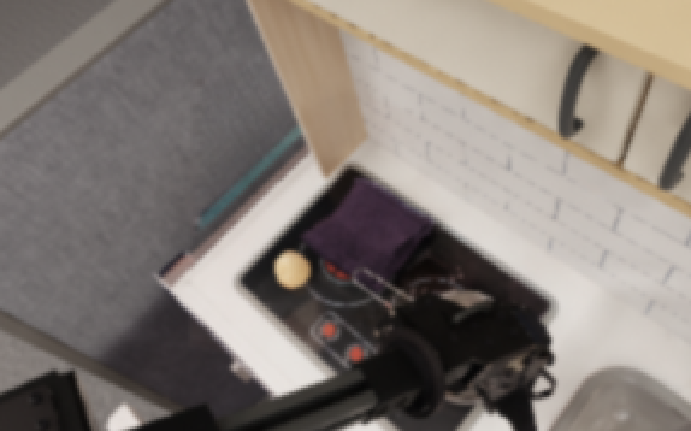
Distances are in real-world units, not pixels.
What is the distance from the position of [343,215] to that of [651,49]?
0.478 meters

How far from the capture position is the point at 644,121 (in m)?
0.289

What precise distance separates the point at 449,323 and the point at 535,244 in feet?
0.980

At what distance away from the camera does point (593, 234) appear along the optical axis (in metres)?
0.535

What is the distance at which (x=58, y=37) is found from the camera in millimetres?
1933

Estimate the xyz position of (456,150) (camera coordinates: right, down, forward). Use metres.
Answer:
(0.108, -0.065, 0.597)

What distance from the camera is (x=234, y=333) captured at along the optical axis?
2.134 ft

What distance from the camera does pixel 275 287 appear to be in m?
0.661

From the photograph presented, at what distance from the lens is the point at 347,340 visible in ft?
2.033

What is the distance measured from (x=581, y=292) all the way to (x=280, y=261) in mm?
296

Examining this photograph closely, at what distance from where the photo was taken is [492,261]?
2.063 ft

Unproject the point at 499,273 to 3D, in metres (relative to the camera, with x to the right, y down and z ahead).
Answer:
(0.154, 0.055, 0.622)

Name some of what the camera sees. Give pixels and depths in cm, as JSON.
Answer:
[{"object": "purple napkin", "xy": [381, 234], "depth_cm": 64.5}]

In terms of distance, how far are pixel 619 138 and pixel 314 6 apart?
0.766 ft

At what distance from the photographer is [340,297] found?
64.2 cm
